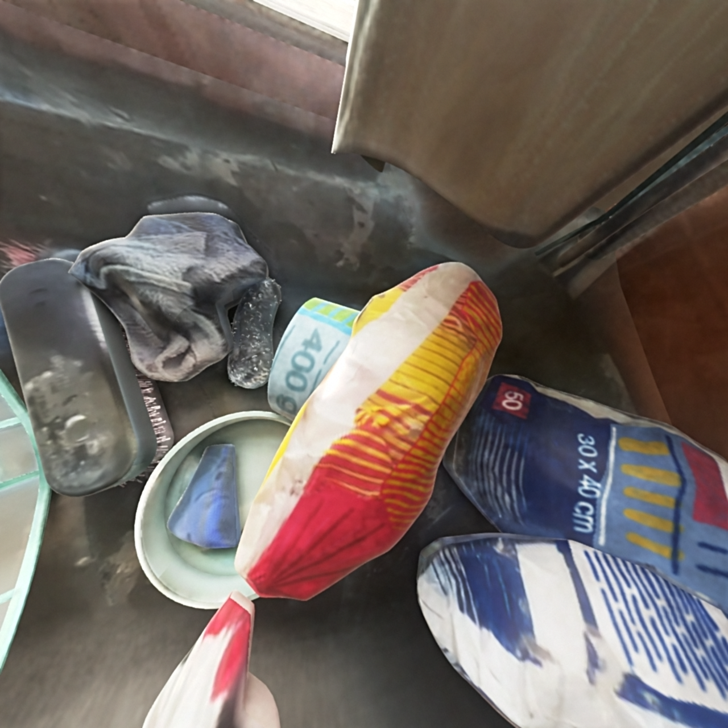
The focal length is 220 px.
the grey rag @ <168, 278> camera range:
16.9 cm
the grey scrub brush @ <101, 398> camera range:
15.7 cm
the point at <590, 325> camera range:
28.4 cm
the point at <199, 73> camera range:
16.0 cm
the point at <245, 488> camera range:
18.3 cm
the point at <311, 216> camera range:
22.2 cm
